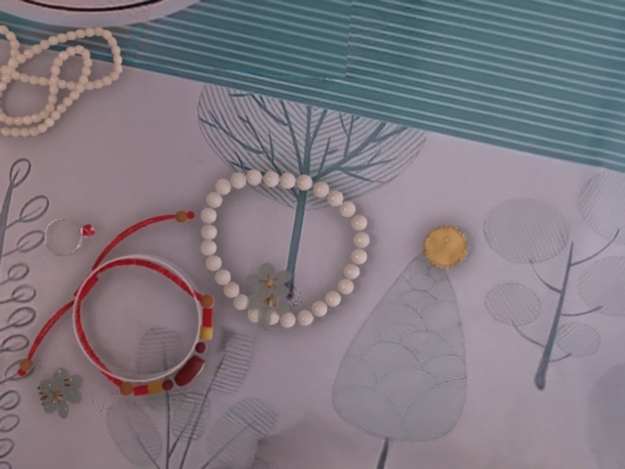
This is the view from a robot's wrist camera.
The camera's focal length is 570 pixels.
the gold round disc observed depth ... 10 in
